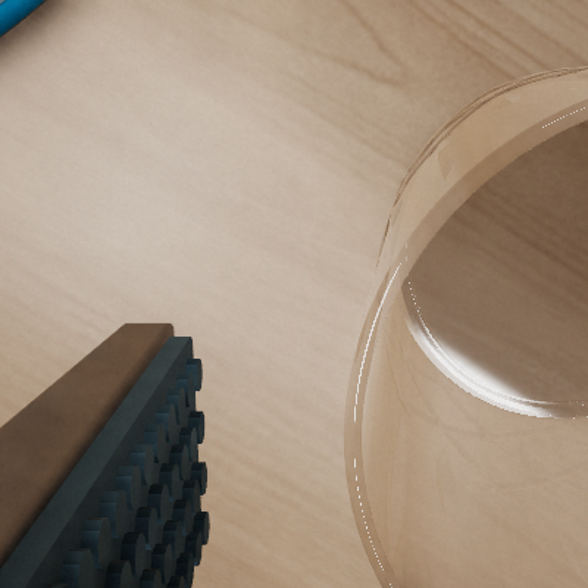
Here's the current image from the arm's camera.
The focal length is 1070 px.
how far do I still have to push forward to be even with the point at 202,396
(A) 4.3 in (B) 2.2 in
(A) 4.3 in

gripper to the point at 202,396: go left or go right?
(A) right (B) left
(B) left

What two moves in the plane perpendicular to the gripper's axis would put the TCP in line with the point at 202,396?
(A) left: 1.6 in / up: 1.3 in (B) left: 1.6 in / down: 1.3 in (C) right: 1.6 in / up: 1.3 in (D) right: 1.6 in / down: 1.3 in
(B) left: 1.6 in / down: 1.3 in

